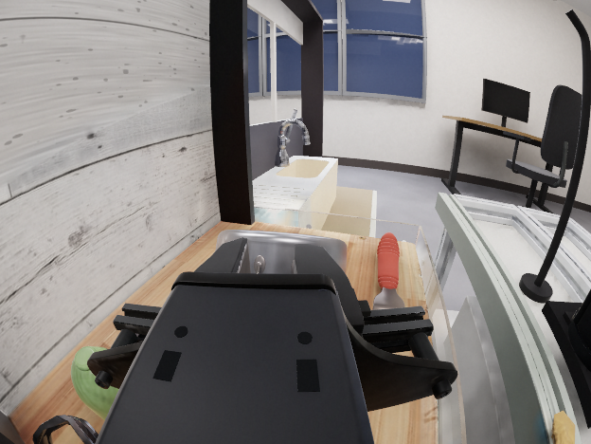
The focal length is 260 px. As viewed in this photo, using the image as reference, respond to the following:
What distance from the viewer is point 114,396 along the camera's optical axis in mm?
84

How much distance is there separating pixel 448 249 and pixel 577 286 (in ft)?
1.053

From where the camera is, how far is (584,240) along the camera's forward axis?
0.334m

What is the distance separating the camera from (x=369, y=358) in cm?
4.6

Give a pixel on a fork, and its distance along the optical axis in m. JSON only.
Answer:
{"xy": [388, 282], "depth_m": 0.204}

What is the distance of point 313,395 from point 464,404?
519 millimetres

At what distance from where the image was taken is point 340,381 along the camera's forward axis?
0.077 ft

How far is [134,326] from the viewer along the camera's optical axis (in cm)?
6.4

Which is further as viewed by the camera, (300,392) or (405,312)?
(405,312)

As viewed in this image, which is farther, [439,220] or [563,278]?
[439,220]

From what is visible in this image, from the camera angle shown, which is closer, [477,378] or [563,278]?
[563,278]

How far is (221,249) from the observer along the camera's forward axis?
0.311 feet

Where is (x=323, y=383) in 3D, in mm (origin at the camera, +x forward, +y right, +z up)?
(23, 3, -16)

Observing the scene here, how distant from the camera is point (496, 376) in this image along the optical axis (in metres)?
0.277

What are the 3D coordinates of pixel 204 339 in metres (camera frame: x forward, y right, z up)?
(0.028, -0.011, -0.014)

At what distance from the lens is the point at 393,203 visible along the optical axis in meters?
1.871

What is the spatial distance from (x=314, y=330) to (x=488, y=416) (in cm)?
44.0
